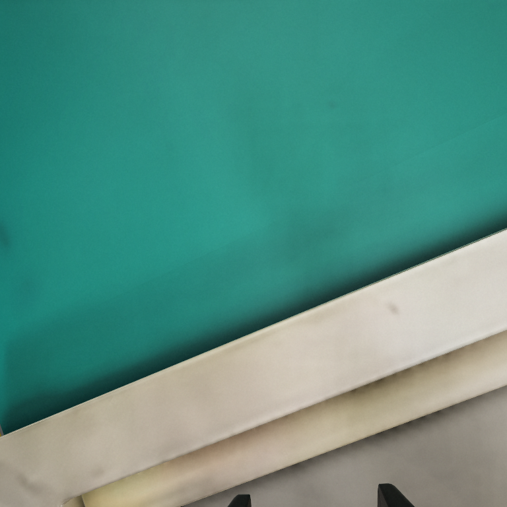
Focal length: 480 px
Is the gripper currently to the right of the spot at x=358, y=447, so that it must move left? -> no
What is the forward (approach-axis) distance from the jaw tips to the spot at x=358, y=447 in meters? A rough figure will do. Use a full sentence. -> The forward offset of the spot at x=358, y=447 from the gripper's fingertips along the approach axis is 0.05 metres.
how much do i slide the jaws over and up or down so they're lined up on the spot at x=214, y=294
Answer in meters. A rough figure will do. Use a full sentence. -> Lining up the fingers on the spot at x=214, y=294 means moving them 0.03 metres left and 0.02 metres up.
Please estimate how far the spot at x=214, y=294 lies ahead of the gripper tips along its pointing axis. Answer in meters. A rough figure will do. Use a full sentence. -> Projected onto the approach axis, the distance from the fingertips to the spot at x=214, y=294 comes to 0.08 metres.
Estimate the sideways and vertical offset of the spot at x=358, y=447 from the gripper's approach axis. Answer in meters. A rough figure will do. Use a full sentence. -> To center the spot at x=358, y=447 on the tool axis, the gripper moves 0.02 metres right and 0.02 metres down.
